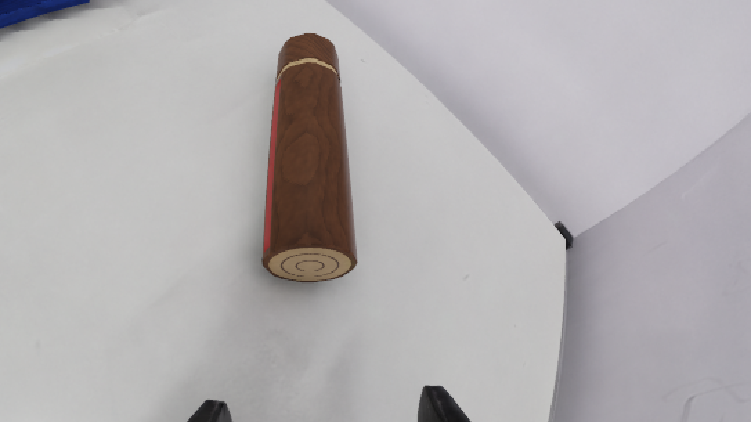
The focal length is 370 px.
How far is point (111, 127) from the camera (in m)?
0.178
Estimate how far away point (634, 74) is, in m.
0.297
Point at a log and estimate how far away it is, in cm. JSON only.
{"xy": [314, 195], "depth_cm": 16.9}
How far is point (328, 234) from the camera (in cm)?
16.0
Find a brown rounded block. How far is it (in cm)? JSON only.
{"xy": [304, 47], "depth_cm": 23.8}
